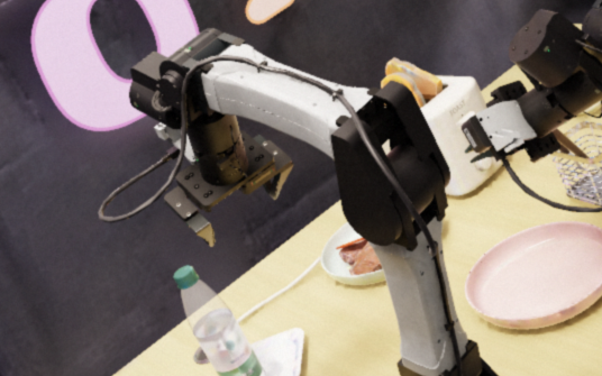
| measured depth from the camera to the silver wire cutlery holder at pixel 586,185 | 1.45 metres |
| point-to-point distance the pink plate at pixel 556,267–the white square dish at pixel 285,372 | 0.42 metres |
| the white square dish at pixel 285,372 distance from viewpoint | 1.46 metres |
